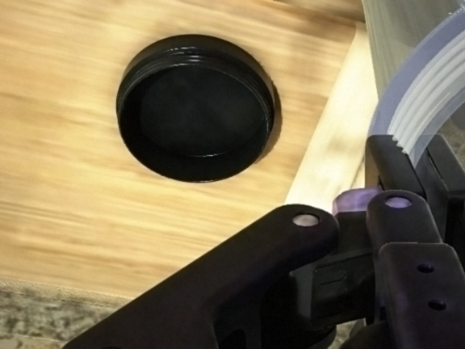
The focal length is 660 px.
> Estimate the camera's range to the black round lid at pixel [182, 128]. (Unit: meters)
Around 0.427 meters
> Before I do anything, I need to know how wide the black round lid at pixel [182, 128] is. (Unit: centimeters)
Around 9.3 centimeters
